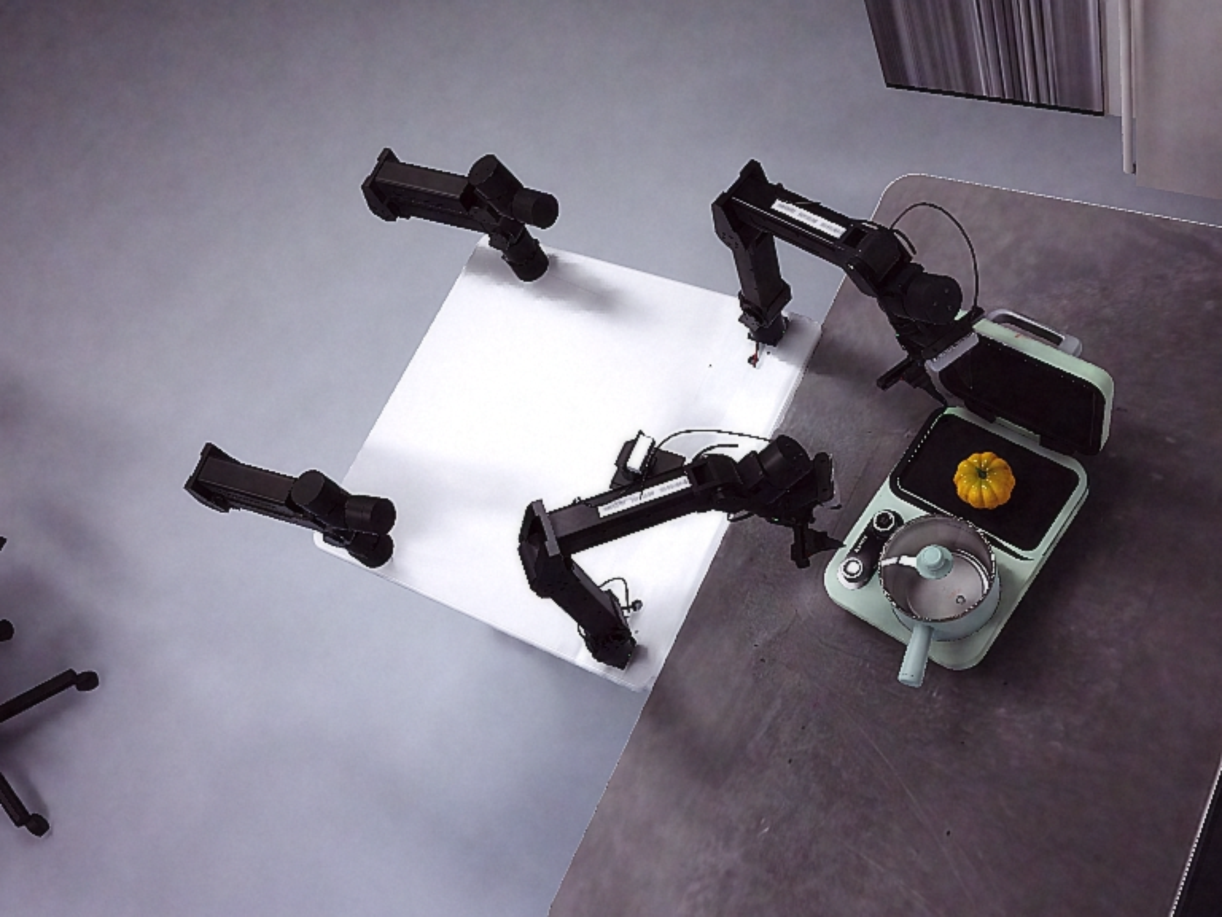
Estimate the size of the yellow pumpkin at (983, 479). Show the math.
True size ≈ 8.4 cm
Edges: (972, 453), (995, 507)
Size in the image = √((995 - 972)² + (507 - 453)²) = 59 px
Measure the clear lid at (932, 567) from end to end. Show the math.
True size ≈ 15.6 cm
Edges: (878, 567), (994, 567)
Size in the image = 994 - 878 = 116 px
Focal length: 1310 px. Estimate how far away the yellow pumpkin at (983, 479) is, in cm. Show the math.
Distance from the camera = focal length · true size / size in the image = 1310 · 8.4 / 59 = 186.5 cm
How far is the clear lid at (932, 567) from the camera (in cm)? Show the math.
Distance from the camera = focal length · true size / size in the image = 1310 · 15.6 / 116 = 176.2 cm
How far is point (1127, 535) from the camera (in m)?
1.87
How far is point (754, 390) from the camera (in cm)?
218.3
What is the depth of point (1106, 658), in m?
1.81
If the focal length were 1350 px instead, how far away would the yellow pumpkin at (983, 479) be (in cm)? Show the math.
Distance from the camera = focal length · true size / size in the image = 1350 · 8.4 / 59 = 192.2 cm
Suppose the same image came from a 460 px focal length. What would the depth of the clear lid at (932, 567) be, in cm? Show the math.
Distance from the camera = focal length · true size / size in the image = 460 · 15.6 / 116 = 61.9 cm
